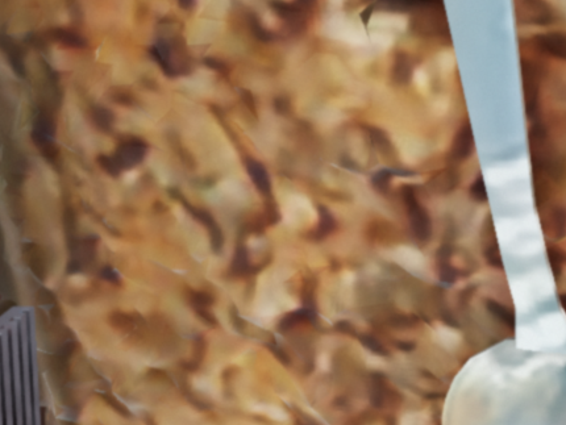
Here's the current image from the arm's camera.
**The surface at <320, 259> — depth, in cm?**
28.0 centimetres.

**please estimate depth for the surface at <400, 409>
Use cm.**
29.5 centimetres.

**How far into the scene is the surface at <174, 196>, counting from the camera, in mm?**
302 millimetres.

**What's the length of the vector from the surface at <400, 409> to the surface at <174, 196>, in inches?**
3.6 inches.

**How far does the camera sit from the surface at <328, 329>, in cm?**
29.3 centimetres.

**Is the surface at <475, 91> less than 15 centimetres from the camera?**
No.

